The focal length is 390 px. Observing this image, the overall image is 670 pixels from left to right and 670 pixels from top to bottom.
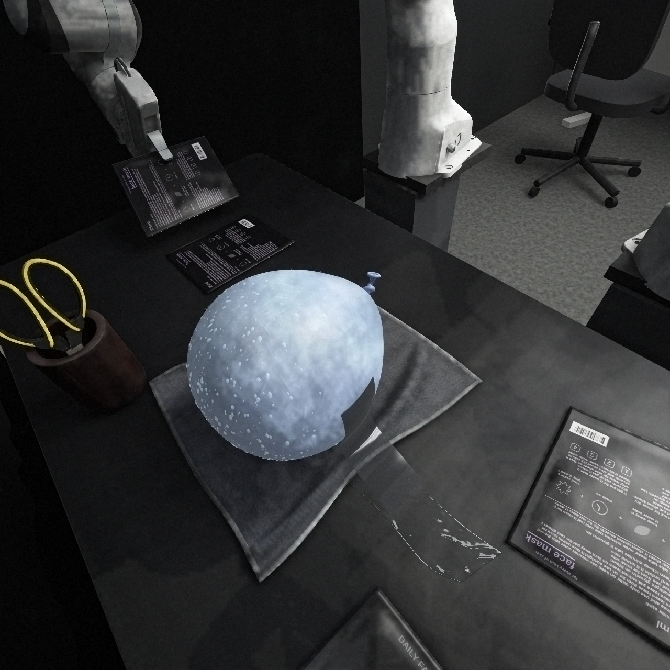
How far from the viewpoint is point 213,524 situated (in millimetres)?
391

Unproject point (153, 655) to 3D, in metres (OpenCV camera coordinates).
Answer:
(-0.152, 0.268, 0.328)

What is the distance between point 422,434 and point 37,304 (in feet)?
2.046

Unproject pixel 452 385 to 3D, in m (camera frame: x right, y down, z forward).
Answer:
(0.140, 0.060, 0.467)

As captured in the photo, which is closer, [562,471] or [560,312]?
[562,471]

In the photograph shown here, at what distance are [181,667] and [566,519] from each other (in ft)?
1.173

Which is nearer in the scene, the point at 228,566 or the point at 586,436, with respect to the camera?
the point at 228,566

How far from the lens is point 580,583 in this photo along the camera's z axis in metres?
0.333

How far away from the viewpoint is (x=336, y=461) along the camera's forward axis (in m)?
0.415

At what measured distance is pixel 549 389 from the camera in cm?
45.6

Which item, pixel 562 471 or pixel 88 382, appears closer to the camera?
pixel 562 471

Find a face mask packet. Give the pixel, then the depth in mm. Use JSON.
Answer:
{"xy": [235, 254], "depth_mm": 659}

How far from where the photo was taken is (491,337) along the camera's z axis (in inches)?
20.11

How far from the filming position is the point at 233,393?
0.308m

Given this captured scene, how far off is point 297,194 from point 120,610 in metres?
0.682

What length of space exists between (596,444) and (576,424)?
0.026 meters

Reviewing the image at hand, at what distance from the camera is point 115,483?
425 mm

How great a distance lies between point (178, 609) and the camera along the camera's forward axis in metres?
0.347

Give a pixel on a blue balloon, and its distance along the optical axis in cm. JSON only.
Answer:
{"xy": [256, 337], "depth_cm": 30.8}

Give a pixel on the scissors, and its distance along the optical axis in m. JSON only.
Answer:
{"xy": [79, 323], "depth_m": 0.439}
